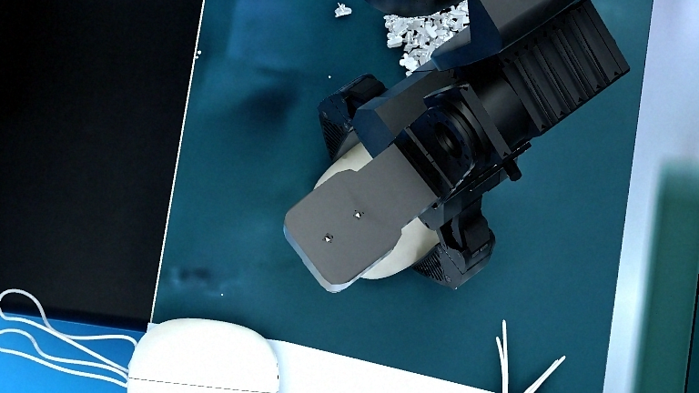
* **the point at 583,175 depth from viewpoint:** 81 cm
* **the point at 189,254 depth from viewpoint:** 81 cm
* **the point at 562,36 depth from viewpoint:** 55 cm
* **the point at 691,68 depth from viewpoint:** 81 cm
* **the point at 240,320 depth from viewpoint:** 81 cm
